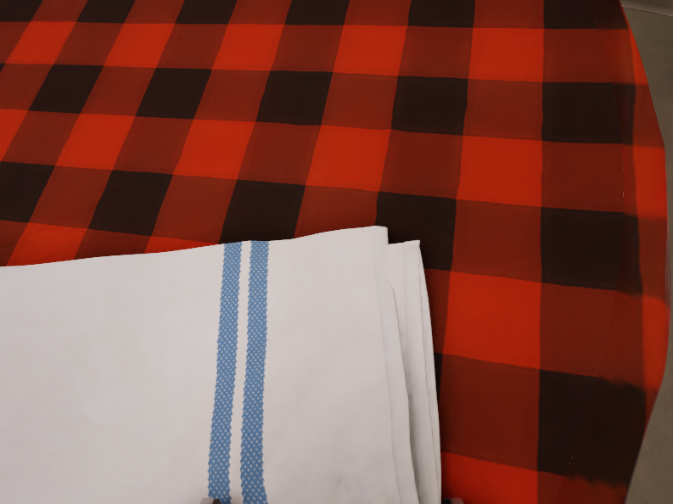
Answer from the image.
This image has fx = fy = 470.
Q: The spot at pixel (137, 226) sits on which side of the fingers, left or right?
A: Left
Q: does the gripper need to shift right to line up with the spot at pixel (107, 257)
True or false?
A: False
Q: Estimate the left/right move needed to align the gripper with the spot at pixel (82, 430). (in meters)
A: Left 0.11 m
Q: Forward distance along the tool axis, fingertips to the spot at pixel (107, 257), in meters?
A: 0.05 m
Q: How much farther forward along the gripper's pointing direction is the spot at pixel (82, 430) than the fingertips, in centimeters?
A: 2 cm
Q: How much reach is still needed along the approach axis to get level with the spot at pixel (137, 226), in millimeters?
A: 69 mm
